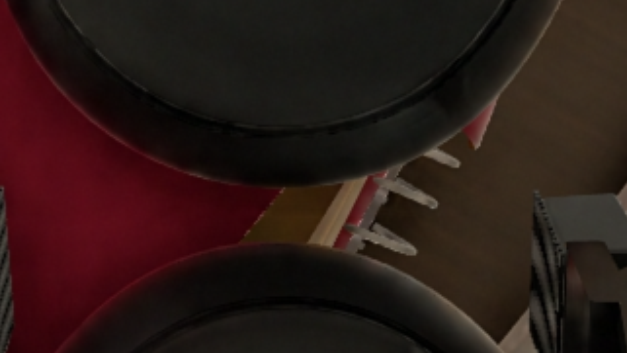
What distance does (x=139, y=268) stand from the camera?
20.7 centimetres

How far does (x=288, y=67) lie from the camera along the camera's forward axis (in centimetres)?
17.9

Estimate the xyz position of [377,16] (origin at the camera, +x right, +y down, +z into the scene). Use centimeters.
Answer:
(0.7, -1.8, 17.9)

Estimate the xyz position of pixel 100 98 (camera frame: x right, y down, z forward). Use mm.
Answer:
(-24, -9, 183)

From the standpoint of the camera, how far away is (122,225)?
0.207m

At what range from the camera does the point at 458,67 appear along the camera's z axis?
0.594 ft

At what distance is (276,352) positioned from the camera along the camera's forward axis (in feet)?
0.592

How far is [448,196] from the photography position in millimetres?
281

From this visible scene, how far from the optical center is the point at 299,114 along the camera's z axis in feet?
0.590

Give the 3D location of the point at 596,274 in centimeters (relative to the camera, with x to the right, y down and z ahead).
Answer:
(2.7, 0.9, 15.7)

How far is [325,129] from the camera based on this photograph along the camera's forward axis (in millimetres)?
182

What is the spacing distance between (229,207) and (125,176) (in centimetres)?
1.4

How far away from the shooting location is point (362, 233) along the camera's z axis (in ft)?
0.862
